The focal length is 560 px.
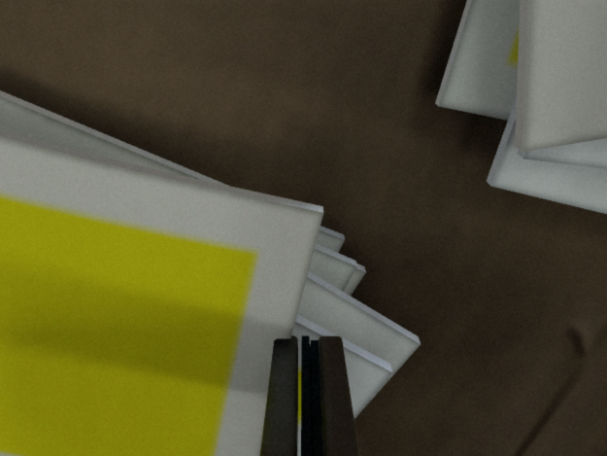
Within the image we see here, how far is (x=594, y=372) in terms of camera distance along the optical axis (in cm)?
20.7

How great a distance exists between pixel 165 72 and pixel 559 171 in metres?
0.112

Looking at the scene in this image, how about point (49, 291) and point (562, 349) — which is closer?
point (49, 291)

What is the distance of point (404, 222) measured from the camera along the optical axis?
0.183m

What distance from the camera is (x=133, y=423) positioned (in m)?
0.155

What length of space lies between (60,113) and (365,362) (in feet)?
0.386

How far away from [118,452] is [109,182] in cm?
8.2

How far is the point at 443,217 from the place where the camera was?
182 millimetres

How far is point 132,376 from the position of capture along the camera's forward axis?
0.149 meters

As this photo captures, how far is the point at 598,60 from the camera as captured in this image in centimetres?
10.4

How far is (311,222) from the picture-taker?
0.131 m

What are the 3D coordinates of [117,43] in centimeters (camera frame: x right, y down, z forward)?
(-5.4, -5.4, 16.2)

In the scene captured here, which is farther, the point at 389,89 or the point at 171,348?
the point at 389,89

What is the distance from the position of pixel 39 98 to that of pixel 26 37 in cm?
1.8

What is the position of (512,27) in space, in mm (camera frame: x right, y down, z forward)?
(49, -47, 131)

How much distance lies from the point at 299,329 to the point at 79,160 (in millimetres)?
69

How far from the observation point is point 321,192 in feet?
0.586

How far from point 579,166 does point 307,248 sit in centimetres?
7.0

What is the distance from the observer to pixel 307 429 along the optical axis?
0.114m

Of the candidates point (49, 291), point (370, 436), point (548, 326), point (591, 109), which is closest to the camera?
point (591, 109)

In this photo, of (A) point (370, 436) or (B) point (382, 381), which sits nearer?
(B) point (382, 381)

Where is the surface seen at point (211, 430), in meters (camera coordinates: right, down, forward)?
(-0.026, 0.057, 0.156)

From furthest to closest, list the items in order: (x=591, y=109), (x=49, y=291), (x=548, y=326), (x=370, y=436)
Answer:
(x=370, y=436), (x=548, y=326), (x=49, y=291), (x=591, y=109)
